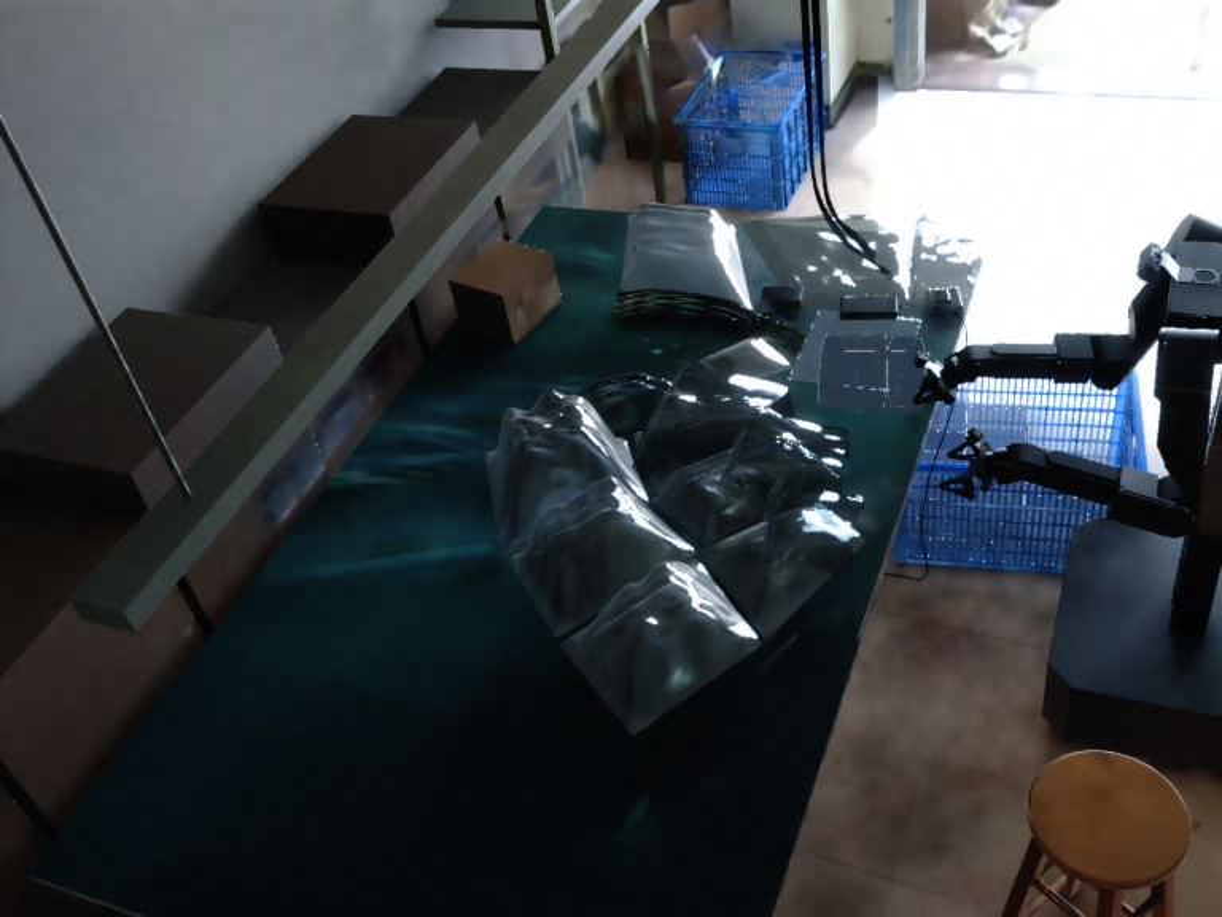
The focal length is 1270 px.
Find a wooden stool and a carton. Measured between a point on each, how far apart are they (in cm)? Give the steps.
Wooden stool: pixel (1135, 812), depth: about 241.1 cm
Carton: pixel (521, 295), depth: about 354.3 cm
Difference across the image: about 168.4 cm
Depth difference = 354.3 - 241.1 = 113.2 cm
Distance = sqrt(difference across the image^2 + depth difference^2) = sqrt(168.4^2 + 113.2^2) = 202.9 cm
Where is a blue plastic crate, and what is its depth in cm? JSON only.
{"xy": [922, 470], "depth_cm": 348.4}
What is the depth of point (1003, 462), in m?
2.727
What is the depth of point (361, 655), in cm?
279.4
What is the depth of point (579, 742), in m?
2.532
